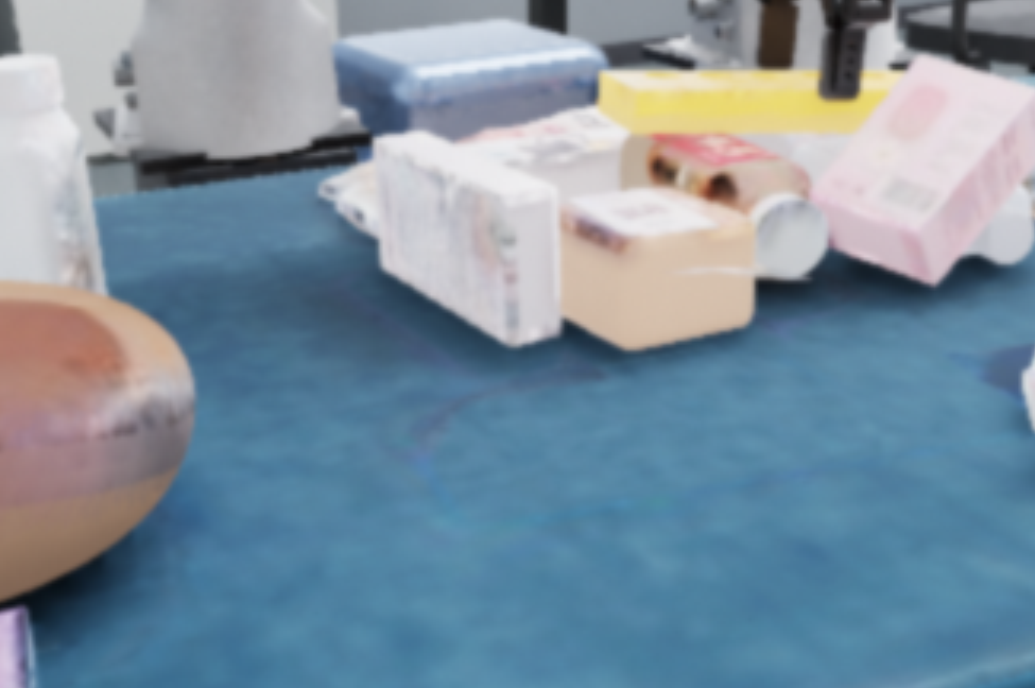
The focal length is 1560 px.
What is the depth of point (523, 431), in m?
0.64
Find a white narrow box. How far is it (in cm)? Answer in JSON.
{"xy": [472, 246], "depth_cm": 74.5}
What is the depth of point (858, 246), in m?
0.80
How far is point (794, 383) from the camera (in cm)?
67.4
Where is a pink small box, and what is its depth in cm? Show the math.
Pixel: (956, 129)
Edge pixels: (856, 257), (1003, 79)
Span in pixels = sqrt((1003 - 856)**2 + (257 - 79)**2) = 231 px
Physical span ~ 11.2 cm
Distance from the camera = focal length * physical span / span in pixels = 1560 * 11.2 / 231 = 75.6 cm
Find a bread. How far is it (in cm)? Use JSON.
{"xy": [663, 253], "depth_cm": 70.5}
